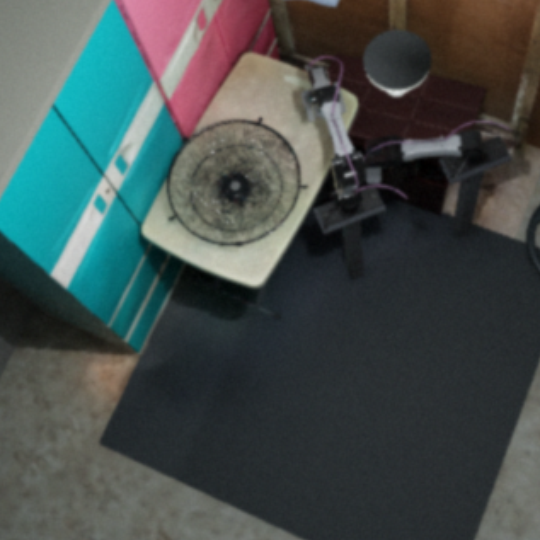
<question>How much farther from the viewer is the spot at pixel x=435, y=169 than the black wire grille at x=242, y=189?</question>
<answer>0.7 meters.</answer>
<question>If you stretched a string from the spot at pixel x=435, y=169 straight to the teal cabinet door at x=108, y=70, how long would it be?</question>
<answer>1.7 meters.</answer>
<question>Which of the spot at pixel x=315, y=130 and the teal cabinet door at x=108, y=70 is at the front, depth-wise?</question>
<answer>The teal cabinet door at x=108, y=70.</answer>
<question>Find the distance between the spot at pixel x=457, y=350 and the camera.</question>
<answer>3.9 meters.</answer>
